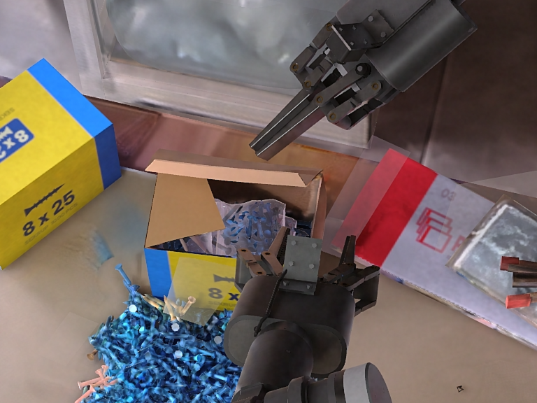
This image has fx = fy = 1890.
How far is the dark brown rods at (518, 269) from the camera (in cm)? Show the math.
Physical span: about 2.7 cm
Edge pixels: (518, 257), (518, 287)
Span in the image = 287 - 257 = 30 px
Distance from the camera = focal length * physical span / span in the image = 1890 * 2.7 / 30 = 170.1 cm
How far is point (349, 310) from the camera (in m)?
1.434
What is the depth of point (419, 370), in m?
1.659
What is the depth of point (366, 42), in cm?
151.5
